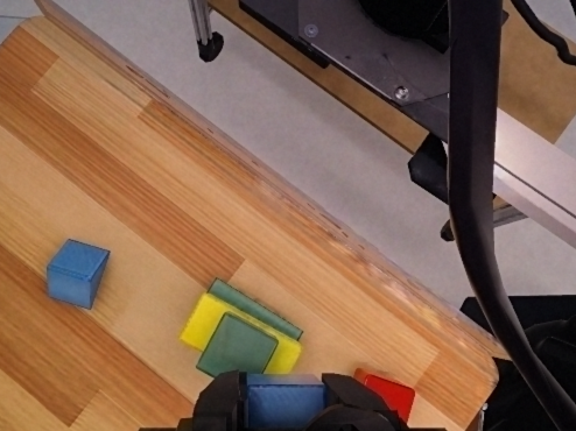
In the approach direction, what's the distance between the fingertips and the green block @ (251, 344) (cm)? Number only. 3.2
Give the lateral move that would center the gripper on the green block @ (251, 344). [cm] left by 1.3
